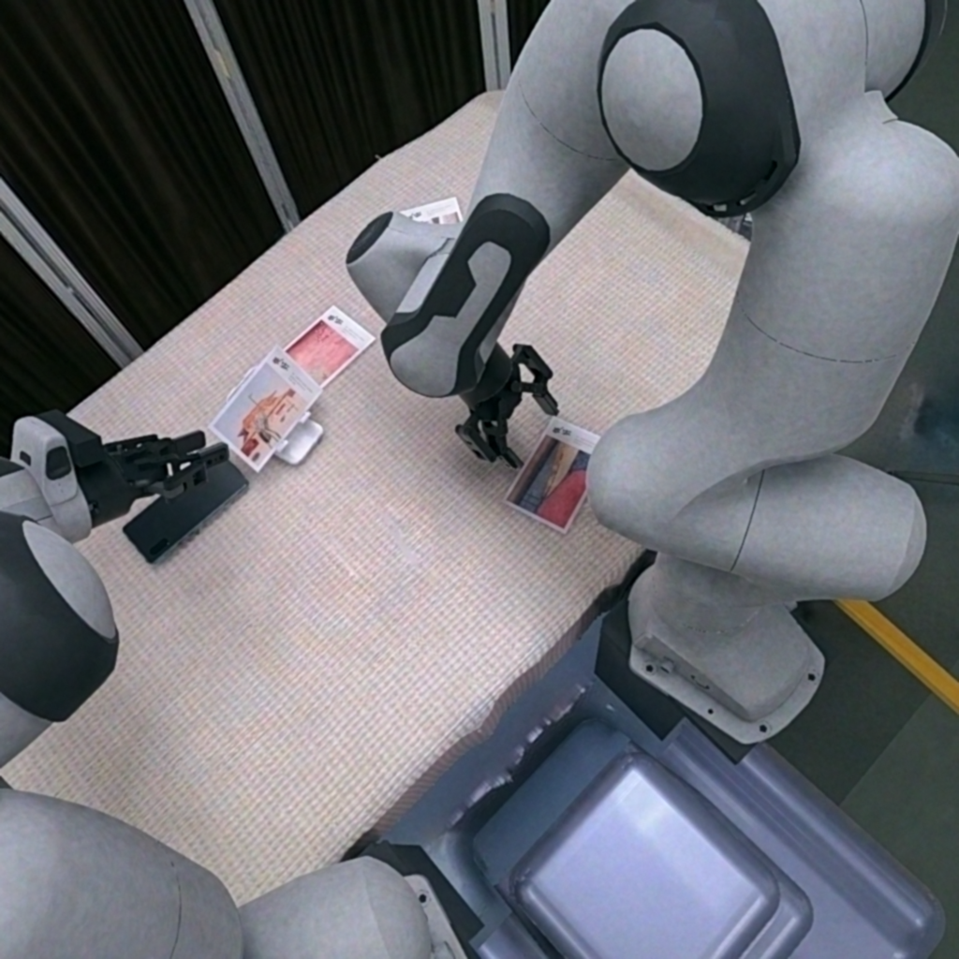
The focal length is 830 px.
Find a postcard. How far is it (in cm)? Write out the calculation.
Location: (282, 390)
Opposite edges: (232, 450), (301, 367)
Span in the image = √((301 − 232)² + (450 − 367)²) = 108 px
Physical span ≈ 14.0 cm
Depth = focal length × physical span / span in the image = 830 × 14.0 / 108 = 107.6 cm
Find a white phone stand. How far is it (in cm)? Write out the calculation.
Location: (302, 442)
Opposite edges: (284, 460), (314, 422)
Span in the image = √((314 − 284)² + (460 − 422)²) = 48 px
Physical span ≈ 6.6 cm
Depth = focal length × physical span / span in the image = 830 × 6.6 / 48 = 114.1 cm
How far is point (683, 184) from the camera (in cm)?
43.3
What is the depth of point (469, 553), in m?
1.030
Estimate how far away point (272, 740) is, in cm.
95.9
